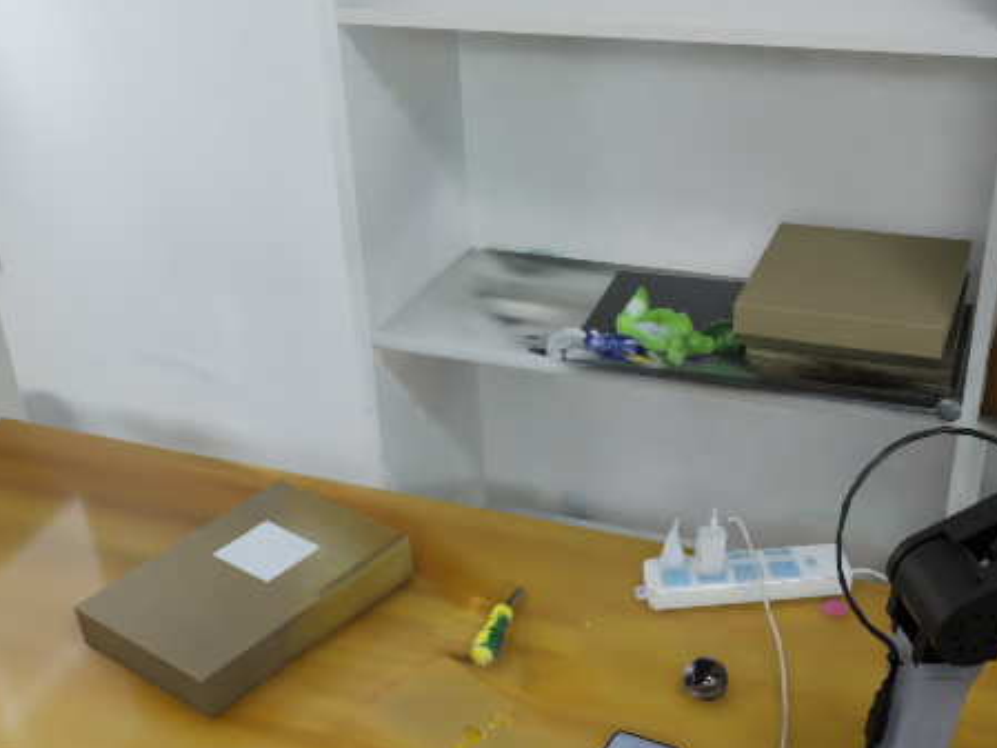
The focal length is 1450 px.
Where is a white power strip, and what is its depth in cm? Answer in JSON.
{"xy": [671, 589], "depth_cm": 168.5}
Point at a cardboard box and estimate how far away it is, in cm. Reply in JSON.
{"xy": [236, 580], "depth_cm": 170.6}
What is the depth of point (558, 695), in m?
1.588
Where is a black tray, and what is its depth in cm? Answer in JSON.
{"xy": [733, 371], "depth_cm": 165.5}
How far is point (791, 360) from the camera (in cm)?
162.9
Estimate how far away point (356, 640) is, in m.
1.694
